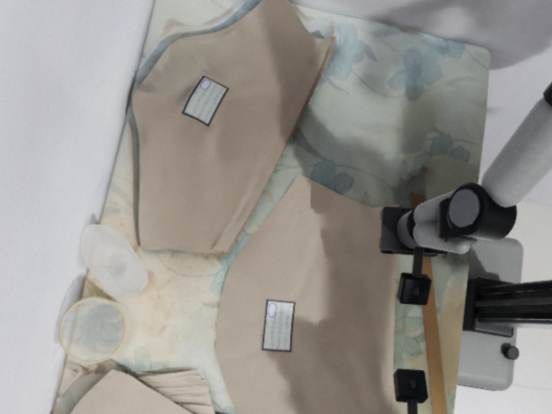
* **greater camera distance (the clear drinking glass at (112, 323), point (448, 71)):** Point (448, 71).
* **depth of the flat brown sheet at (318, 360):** 0.886 m.
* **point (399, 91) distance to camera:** 0.992 m.
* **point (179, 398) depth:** 0.845 m.
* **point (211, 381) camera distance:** 0.869 m.
